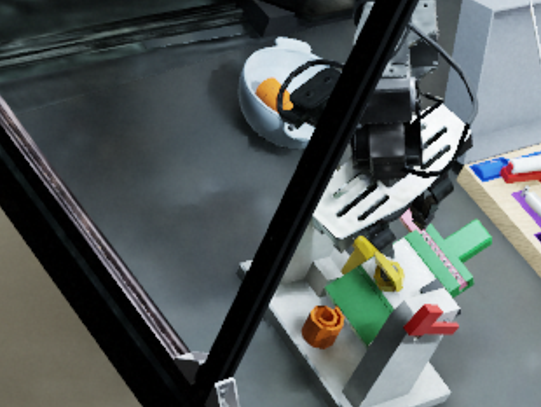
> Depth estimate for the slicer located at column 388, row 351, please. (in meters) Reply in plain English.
I'd estimate 1.37 m.
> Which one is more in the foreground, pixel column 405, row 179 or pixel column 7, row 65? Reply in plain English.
Pixel column 405, row 179.
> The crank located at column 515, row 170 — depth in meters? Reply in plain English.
That's 1.69 m.
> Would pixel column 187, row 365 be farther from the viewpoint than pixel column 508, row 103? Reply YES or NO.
NO
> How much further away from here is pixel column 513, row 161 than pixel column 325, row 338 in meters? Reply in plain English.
Pixel column 513, row 161 sits 0.24 m further back.
